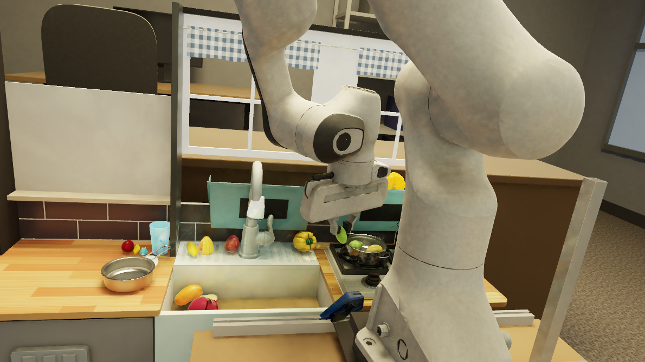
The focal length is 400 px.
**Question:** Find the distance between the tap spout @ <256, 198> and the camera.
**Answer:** It's 78.8 cm away.

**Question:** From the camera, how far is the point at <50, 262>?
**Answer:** It's roughly 81.7 cm from the lens.

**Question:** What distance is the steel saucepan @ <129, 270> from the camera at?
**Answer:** I'd say 81.7 cm.

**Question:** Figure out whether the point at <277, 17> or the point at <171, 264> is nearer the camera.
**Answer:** The point at <277, 17>, it seems.

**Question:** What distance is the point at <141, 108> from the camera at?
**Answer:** The camera is 86.3 cm from the point at <141, 108>.

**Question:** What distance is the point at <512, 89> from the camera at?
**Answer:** Looks like 34.8 cm.

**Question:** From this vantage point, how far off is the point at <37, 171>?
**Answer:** It's about 85.7 cm away.

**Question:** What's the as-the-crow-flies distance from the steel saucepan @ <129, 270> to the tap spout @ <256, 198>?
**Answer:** I'd say 30.3 cm.

